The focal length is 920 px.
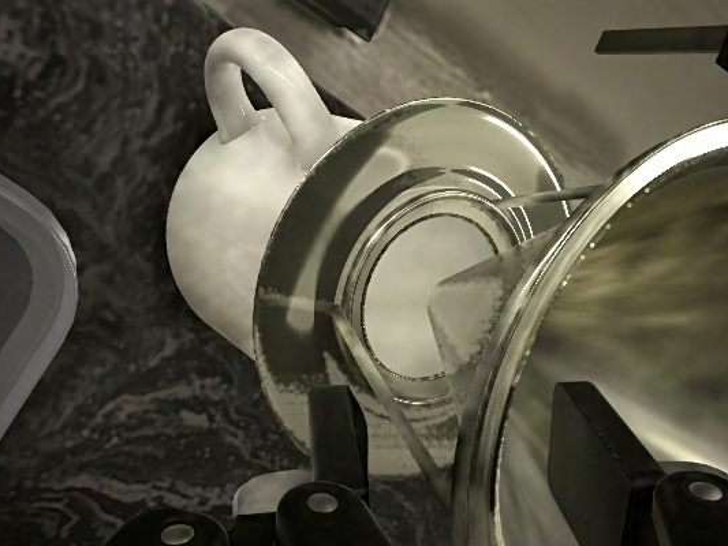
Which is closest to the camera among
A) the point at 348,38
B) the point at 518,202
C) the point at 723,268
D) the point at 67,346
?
the point at 723,268

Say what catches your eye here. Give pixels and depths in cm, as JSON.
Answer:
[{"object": "coffee dripper stand", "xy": [297, 311], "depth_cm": 21.2}]

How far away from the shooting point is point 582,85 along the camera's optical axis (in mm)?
1565

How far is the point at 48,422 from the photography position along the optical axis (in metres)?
0.28

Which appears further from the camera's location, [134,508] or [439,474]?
[134,508]

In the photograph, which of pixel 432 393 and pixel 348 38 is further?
pixel 348 38

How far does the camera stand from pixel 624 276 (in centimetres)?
21.1

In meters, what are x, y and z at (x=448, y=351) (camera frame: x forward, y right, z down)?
(0.193, 0.018, 0.016)

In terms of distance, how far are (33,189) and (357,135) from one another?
0.11 meters

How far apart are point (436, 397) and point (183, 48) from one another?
12.9cm

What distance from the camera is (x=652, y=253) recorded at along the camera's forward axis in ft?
0.66

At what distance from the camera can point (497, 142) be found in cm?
23.2

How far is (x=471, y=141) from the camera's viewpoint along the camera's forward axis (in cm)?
22.8

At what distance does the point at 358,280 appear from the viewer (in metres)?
0.22

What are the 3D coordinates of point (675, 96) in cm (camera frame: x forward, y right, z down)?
(169.6, 56.8, -32.3)

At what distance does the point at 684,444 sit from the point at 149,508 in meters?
0.18

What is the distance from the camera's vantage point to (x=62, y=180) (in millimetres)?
265

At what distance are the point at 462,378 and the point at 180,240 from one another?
0.12 m
